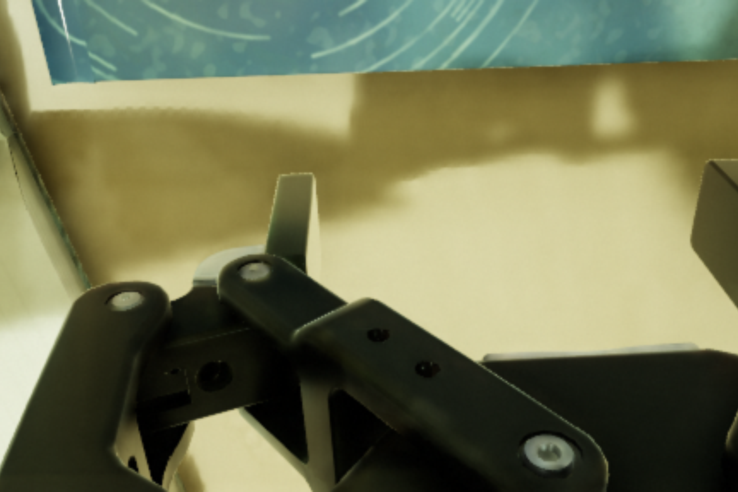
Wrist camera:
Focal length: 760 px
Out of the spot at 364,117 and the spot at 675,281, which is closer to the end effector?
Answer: the spot at 364,117
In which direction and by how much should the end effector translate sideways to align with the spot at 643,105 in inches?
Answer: right: 1.4 inches
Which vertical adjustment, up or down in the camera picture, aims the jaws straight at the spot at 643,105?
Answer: up
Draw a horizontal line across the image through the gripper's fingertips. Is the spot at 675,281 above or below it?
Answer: below
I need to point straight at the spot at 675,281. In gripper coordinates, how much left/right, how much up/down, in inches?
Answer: right: 2.1 inches, then down: 1.5 inches
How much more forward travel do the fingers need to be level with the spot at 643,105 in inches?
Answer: 0.6 inches
